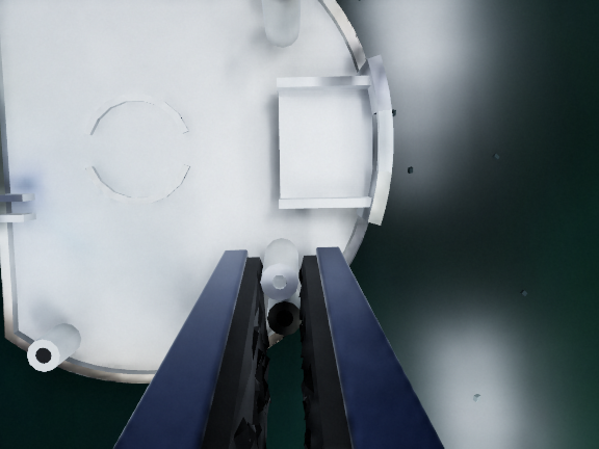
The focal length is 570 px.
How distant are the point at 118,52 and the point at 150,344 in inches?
2.06

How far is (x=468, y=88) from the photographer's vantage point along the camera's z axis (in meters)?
0.12

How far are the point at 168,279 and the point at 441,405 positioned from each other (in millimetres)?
65

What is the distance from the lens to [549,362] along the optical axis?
12.3 cm

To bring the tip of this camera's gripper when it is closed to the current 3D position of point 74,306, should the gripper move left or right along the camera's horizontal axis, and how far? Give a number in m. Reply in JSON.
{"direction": "left", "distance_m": 0.039}

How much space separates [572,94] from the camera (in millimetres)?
117

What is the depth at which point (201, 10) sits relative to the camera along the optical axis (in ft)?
0.32

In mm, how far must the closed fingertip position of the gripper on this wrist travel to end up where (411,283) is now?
39

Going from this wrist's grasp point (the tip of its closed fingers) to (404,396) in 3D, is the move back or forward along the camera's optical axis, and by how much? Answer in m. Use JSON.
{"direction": "back", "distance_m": 0.046}

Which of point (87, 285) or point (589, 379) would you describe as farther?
point (589, 379)

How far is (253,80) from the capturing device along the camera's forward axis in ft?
0.32

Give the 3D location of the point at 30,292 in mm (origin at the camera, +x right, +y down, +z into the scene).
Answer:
(-49, 12, 101)

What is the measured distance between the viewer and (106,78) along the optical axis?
0.10 metres

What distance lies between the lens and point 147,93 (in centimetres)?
9.8

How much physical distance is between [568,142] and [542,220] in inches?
0.65

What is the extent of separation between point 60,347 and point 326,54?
0.07 meters

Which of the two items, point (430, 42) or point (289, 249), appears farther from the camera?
point (430, 42)

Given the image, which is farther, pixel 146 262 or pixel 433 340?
pixel 433 340

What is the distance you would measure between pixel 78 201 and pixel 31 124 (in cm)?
1.6

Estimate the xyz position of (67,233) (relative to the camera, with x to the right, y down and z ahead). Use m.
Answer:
(-0.042, 0.002, 0.100)

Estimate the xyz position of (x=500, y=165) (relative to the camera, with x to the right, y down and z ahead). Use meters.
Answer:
(0.041, -0.012, 0.118)

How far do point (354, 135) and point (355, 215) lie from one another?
16mm

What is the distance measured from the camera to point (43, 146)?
98 millimetres

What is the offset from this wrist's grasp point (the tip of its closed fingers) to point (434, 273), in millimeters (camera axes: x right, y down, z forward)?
(31, -7, 29)

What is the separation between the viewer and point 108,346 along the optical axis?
10.2 centimetres
